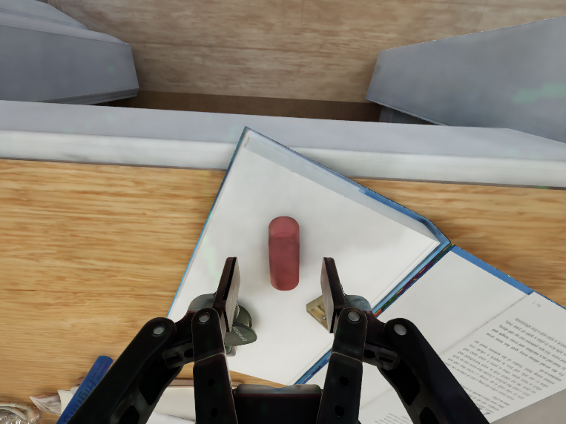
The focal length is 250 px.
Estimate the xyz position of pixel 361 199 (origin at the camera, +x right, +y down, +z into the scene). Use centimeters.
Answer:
(5.4, -0.9, 17.0)

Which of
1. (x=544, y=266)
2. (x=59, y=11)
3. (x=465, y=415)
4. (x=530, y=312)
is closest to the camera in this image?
(x=465, y=415)

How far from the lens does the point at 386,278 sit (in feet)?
0.62

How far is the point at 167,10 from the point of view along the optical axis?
0.71 m

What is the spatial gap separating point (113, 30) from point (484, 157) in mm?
993

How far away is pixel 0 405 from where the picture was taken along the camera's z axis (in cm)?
34.3

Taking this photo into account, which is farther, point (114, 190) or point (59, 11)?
point (59, 11)

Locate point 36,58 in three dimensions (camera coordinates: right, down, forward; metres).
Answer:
(-0.474, -0.295, 0.470)

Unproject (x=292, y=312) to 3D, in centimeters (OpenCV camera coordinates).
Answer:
(0.8, 8.7, 21.1)

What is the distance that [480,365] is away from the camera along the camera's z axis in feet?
0.67

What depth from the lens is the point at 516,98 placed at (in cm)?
29.6

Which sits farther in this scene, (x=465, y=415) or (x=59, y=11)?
(x=59, y=11)

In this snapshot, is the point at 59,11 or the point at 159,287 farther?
the point at 59,11

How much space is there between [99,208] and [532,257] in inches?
14.62

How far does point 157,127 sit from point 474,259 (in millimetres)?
263

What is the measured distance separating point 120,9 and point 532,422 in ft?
4.04

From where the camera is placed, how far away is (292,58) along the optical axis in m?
0.76

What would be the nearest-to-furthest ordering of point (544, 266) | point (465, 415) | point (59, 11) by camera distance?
point (465, 415), point (544, 266), point (59, 11)

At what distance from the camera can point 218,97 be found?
2.698ft

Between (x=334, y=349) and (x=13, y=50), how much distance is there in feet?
2.25

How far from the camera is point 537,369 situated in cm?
19.6

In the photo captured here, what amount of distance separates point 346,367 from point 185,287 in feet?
0.49

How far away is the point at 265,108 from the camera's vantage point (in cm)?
83.9
